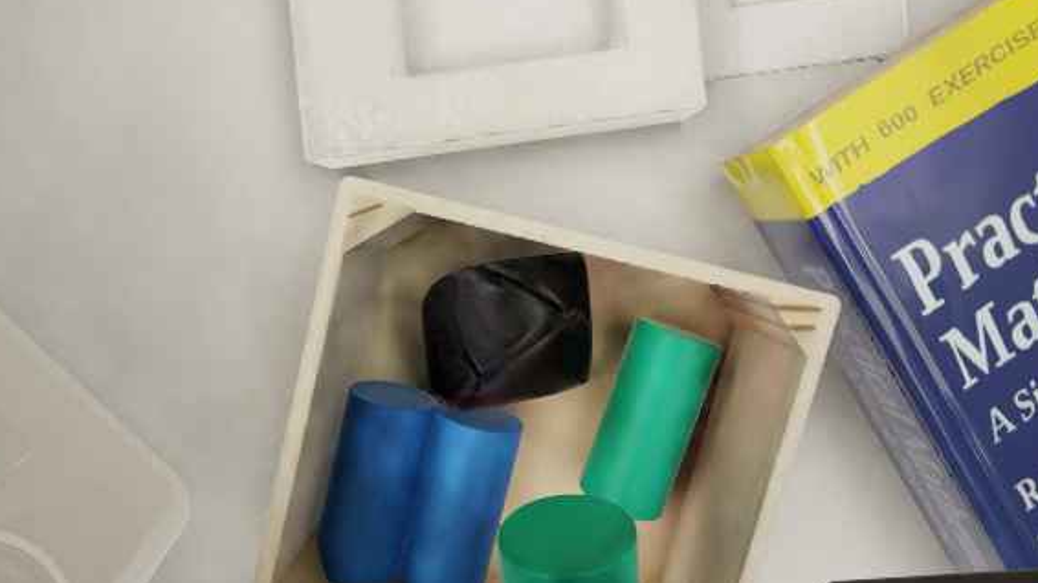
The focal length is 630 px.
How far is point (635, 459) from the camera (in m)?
0.196
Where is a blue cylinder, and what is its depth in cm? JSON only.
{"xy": [431, 567], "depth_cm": 19.9}
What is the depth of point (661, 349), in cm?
19.4
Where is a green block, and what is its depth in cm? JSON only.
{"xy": [677, 360], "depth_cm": 19.2}
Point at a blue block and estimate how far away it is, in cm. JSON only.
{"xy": [360, 528], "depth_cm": 19.6}
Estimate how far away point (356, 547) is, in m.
0.197
